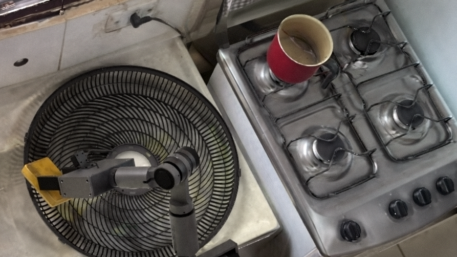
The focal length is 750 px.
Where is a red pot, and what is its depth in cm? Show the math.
Location: (297, 51)
Opposite edges: (274, 37), (340, 70)
Size in pixels = √((340 − 274)² + (70 − 37)²) = 74 px
Physical size ≈ 17.1 cm
Distance = focal length × physical size ÷ size in pixels = 750 × 17.1 ÷ 74 = 173.3 cm
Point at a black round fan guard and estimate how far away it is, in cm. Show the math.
Location: (156, 163)
Opposite edges: (48, 97), (238, 187)
Size in pixels = √((238 − 48)² + (187 − 97)²) = 210 px
Physical size ≈ 49.4 cm
Distance = focal length × physical size ÷ size in pixels = 750 × 49.4 ÷ 210 = 176.4 cm
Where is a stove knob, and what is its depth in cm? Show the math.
Location: (347, 231)
Opposite edges: (350, 219), (350, 242)
Size in pixels = 242 − 219 = 23 px
Physical size ≈ 5.3 cm
Distance = focal length × physical size ÷ size in pixels = 750 × 5.3 ÷ 23 = 172.8 cm
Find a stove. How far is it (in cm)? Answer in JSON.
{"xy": [339, 95], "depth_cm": 185.6}
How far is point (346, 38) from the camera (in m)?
1.945
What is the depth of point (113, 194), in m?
1.751
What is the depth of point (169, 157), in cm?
143.9
